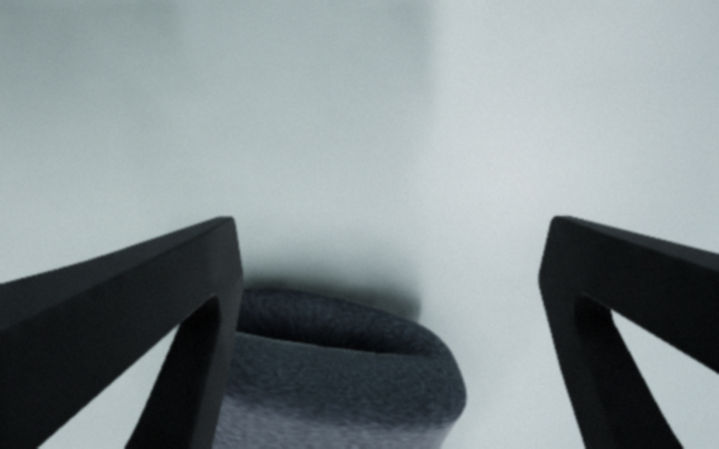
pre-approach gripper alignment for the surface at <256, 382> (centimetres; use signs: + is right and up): -3.1, -4.6
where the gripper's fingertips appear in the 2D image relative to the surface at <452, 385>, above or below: above
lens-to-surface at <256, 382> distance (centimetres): 12.0
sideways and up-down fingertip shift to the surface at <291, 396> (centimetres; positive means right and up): -2.2, -4.8
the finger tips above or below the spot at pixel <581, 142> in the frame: below
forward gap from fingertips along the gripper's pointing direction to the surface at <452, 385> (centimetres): 1.6
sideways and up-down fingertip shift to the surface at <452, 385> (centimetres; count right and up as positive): +1.9, -5.4
